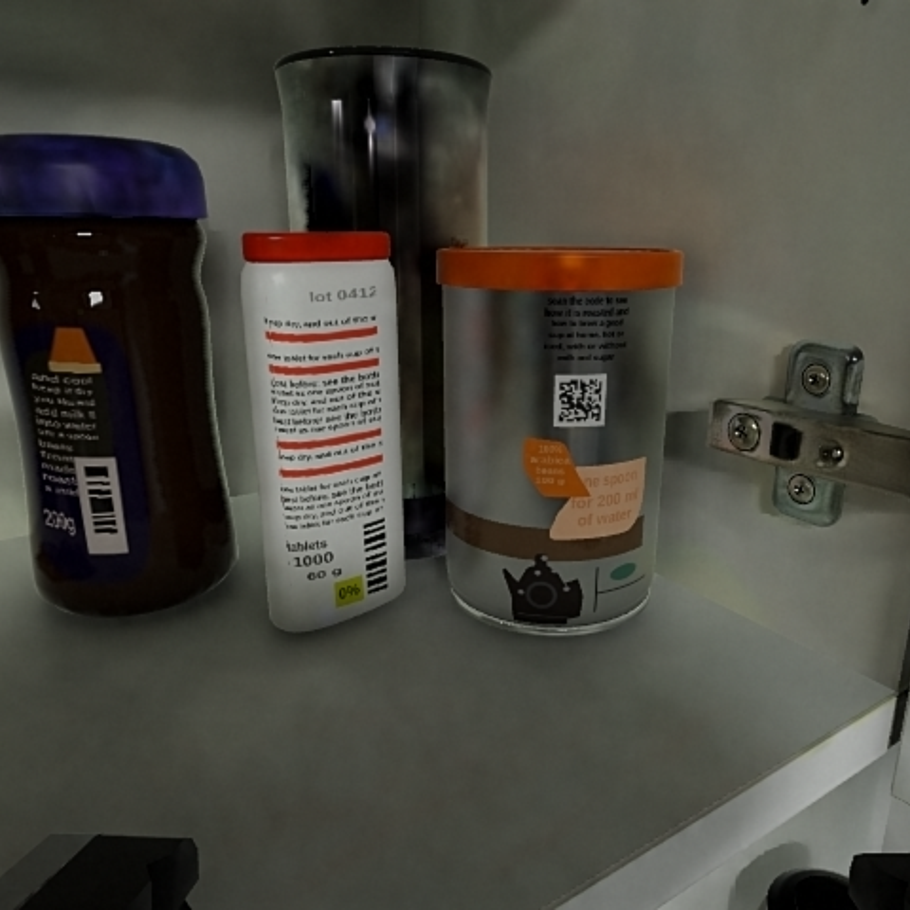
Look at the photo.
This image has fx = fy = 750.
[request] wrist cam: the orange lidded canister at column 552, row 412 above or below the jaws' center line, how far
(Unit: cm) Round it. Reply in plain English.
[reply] Estimate: 6 centimeters up.
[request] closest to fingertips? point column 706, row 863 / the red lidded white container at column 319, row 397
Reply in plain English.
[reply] Nearer: point column 706, row 863
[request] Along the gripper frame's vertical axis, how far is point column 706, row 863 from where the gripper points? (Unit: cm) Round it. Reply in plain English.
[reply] Go 4 centimeters down.
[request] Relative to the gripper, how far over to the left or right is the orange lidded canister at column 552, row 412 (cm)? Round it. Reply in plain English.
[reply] 1 centimeter to the right, roughly.
